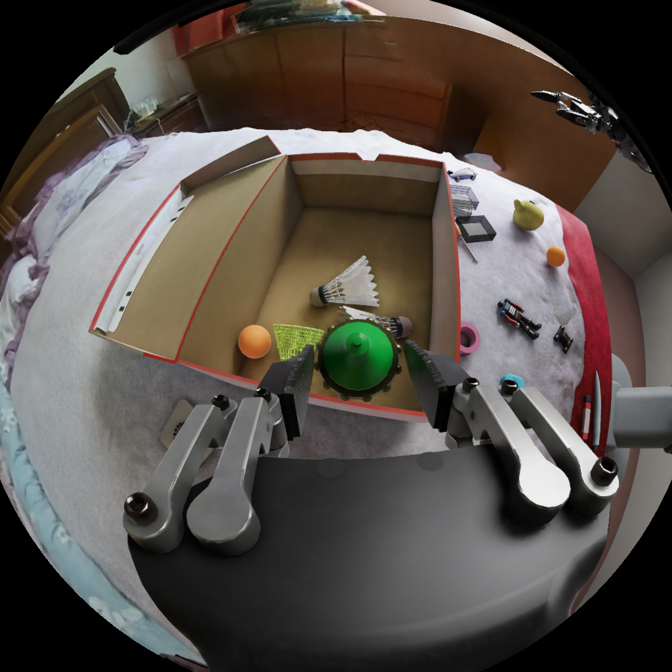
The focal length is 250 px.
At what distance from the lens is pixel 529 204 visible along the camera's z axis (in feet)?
1.062

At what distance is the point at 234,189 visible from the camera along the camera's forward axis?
0.961 feet

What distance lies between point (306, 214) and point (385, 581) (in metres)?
0.440

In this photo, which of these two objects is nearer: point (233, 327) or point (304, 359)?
point (304, 359)

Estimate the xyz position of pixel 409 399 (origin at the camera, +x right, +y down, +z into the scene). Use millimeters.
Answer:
(82, 71, 266)

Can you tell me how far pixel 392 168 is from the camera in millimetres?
288

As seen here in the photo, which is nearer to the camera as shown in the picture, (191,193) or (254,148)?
(254,148)

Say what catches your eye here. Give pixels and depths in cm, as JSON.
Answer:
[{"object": "white shuttlecock", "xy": [362, 289], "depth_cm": 26.9}, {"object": "yellow-green shuttlecock", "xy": [320, 334], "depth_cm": 27.0}, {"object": "orange ball", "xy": [251, 340], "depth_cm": 27.1}]

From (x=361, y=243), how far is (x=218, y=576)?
0.375 m

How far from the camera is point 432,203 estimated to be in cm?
32.8

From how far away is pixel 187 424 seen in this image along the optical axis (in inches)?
1.93

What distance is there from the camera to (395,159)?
0.891 ft

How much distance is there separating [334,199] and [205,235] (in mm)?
213

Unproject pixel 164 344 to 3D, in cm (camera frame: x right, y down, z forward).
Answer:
(-16.7, 0.8, 20.6)

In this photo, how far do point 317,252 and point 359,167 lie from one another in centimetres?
14.1

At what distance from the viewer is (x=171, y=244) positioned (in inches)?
11.51

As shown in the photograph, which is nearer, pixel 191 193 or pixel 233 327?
pixel 233 327

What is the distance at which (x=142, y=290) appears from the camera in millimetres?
273
